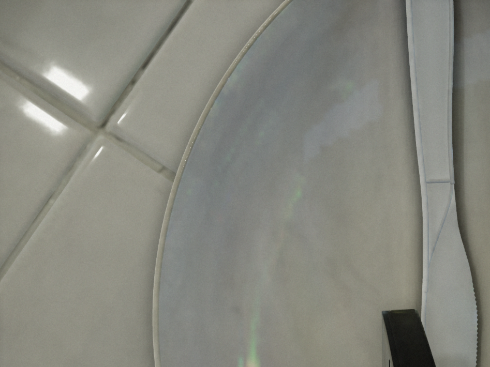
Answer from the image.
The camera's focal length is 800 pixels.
(1) Along the viewing direction, how far away is the white utensil @ (444,332)?
A) 4 in B) 8 in
Solution: B
(2) Along the viewing direction, how far away is the surface at (119,340)?
A) 17 in B) 12 in C) 9 in
Solution: C
(3) Along the viewing direction, how far away is the surface at (278,72)?
A) 12 in B) 8 in C) 20 in D) 5 in
Solution: B
(4) Must the jaws be moved left so they line up with the surface at (119,340)?
A) No B) Yes
Solution: B
(5) Should the end effector go left or right so it's aligned with the surface at (278,72)?
A) left B) right
Solution: A
